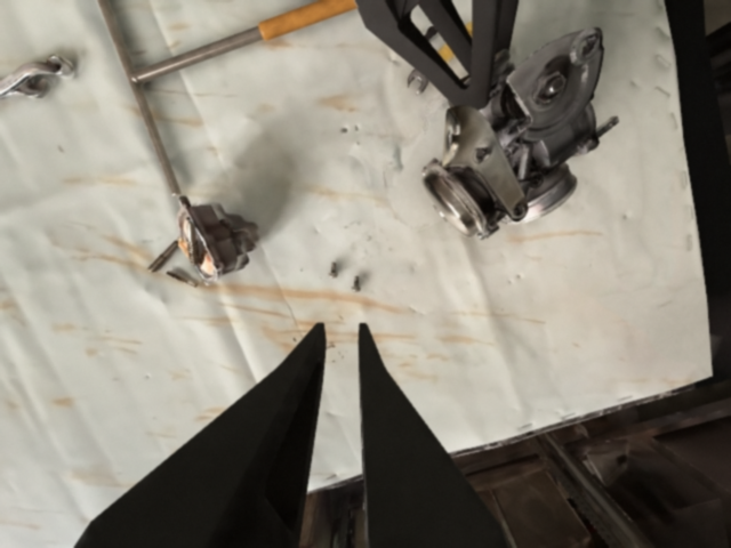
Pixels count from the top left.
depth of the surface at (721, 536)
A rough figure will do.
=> ~78 cm
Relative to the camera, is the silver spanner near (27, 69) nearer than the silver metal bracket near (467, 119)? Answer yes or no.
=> no
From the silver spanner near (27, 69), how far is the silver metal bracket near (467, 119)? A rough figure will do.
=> ~34 cm
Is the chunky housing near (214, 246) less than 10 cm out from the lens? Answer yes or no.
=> no
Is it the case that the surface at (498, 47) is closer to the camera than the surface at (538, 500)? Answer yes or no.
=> yes
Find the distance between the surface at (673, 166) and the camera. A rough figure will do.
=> ~21 cm
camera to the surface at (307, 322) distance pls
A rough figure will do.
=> ~24 cm
